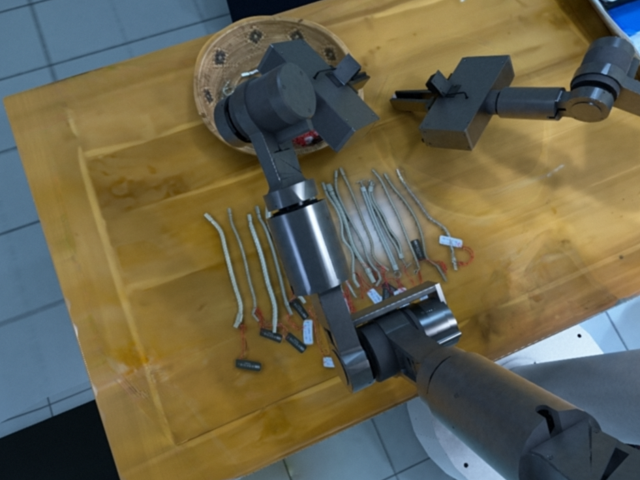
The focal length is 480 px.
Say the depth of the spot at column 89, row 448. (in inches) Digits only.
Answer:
53.8
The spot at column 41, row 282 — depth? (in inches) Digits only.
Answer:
59.5
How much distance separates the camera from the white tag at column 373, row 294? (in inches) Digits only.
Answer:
31.0
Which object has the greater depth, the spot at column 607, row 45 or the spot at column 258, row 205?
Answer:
spot at column 258, row 205
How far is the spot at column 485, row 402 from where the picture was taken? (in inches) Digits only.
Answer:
14.5
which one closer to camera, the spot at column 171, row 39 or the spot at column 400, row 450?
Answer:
spot at column 400, row 450
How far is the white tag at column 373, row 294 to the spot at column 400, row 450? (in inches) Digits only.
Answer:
33.7
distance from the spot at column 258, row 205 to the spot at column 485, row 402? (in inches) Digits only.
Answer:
21.4
